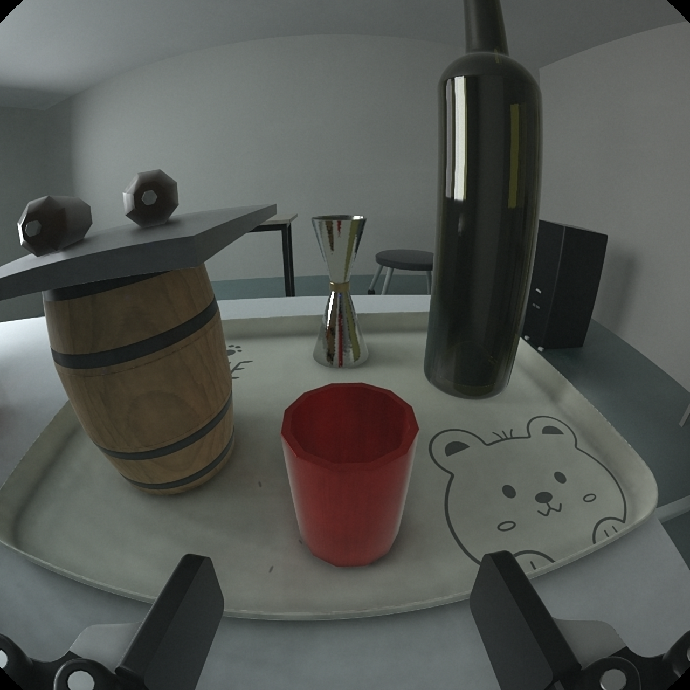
Does the gap between the lens and the slate at (35, 275) exceed 4.2 centimeters?
=> Yes
Is the surface at (582, 449) or the side table at (276, 225) the nearer one?
=> surface at (582, 449)
From where this photo was taken, how far away is the jigger at (338, 317)? (Unit: centimetres)
=> 25.1
Can you tell how far the wine bottle at (489, 236) is from the camera? (Unit: centimetres)
=> 16.6
Depth order question: does the red cup at (335, 481) come after the stool at (425, 261) going away from the camera?
=> No
